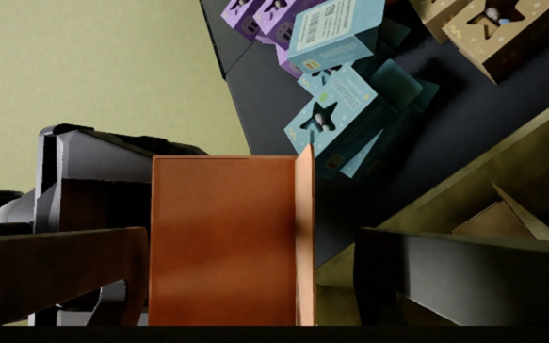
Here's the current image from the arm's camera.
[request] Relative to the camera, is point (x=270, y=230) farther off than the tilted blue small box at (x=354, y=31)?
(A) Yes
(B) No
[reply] B
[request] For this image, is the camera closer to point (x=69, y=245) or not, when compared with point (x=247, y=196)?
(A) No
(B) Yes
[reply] B
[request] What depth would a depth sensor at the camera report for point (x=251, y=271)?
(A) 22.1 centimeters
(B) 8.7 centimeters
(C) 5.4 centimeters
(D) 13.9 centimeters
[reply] B
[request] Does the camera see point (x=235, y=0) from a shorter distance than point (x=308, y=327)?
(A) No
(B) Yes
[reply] A
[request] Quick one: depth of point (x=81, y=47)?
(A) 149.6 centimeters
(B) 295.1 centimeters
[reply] A
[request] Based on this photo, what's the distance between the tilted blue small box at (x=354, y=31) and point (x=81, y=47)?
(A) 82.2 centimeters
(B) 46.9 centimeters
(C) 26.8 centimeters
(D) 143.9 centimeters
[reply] D
